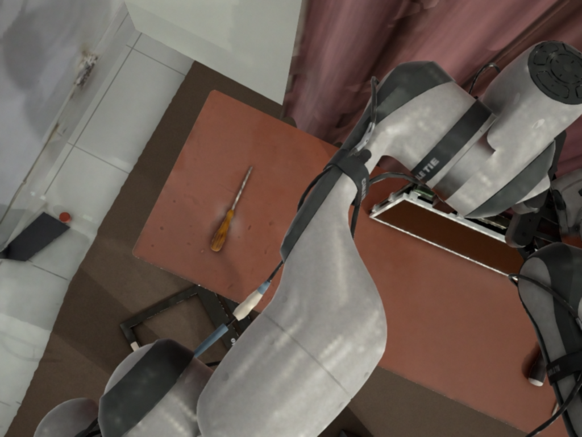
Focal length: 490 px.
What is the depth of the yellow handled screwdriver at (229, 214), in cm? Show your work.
Actual span ≈ 21.8 cm
Edges: (214, 250), (252, 165)
Apparent span = √((252 − 214)² + (250 − 165)²) = 93 px
Distance from the camera = focal length × actual span / apparent span = 490 × 21.8 / 93 = 114.9 cm
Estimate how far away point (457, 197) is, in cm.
48.1
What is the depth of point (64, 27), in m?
1.266
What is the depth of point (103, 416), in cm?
44.6
